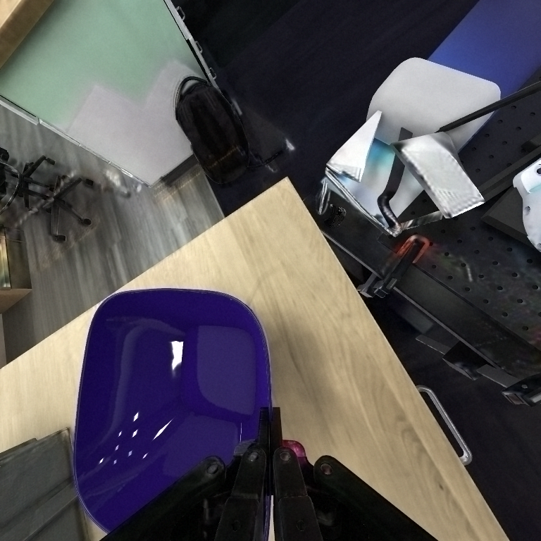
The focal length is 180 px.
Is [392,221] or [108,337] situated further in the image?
[392,221]

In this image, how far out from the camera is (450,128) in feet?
0.77

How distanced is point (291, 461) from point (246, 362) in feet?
0.43

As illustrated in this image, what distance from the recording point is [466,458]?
25.4 cm

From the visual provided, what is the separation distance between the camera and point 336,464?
0.270 feet

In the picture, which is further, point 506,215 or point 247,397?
point 506,215

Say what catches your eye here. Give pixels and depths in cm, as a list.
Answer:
- drawer [468,456]: 25.3 cm

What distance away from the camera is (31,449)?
27.6 cm

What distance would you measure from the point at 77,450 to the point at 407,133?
54.5 cm

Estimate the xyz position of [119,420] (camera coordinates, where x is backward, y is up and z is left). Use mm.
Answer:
(-192, -162, 163)

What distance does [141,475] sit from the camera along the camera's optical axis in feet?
0.58

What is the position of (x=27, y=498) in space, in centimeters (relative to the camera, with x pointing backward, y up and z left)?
(-25.4, -32.3, 34.5)

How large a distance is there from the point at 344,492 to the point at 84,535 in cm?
49.9

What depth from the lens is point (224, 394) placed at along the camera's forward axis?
0.21 m

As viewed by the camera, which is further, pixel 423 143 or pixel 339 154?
pixel 339 154

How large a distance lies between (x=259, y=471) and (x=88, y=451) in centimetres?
21.2

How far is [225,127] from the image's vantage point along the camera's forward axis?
1.09 meters

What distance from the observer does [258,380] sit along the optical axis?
0.19 m
